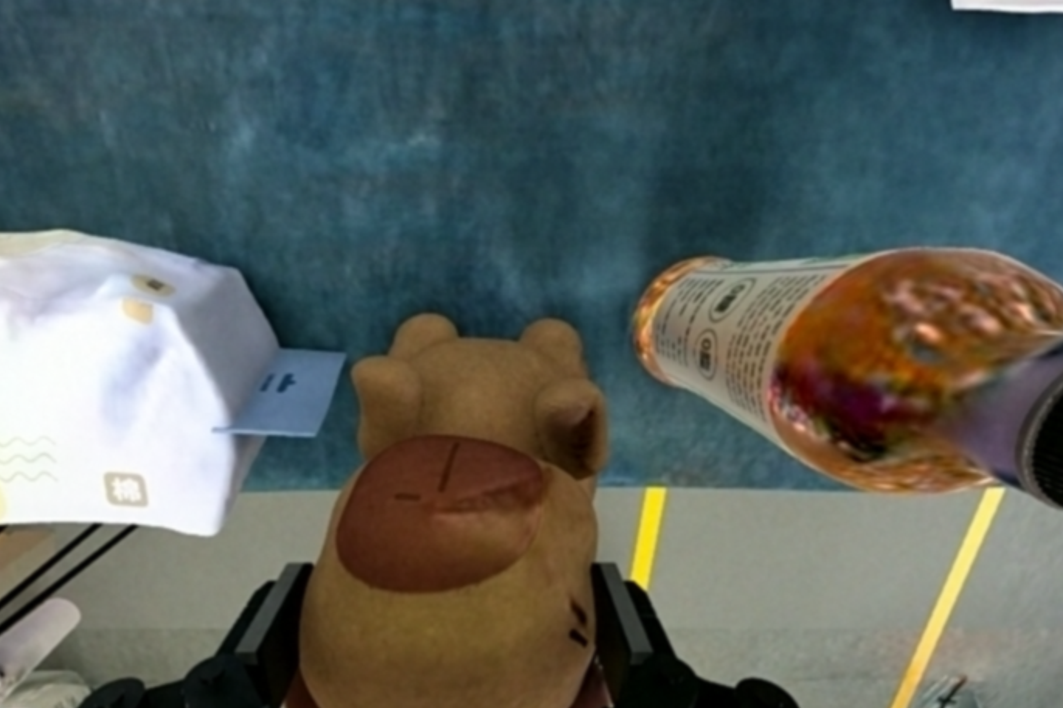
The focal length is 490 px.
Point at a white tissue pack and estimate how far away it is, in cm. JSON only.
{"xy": [185, 379], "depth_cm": 17.0}
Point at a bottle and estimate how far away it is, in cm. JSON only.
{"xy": [823, 333], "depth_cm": 11.8}
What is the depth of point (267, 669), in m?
0.119
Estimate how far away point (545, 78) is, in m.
0.233
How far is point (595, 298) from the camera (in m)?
0.268
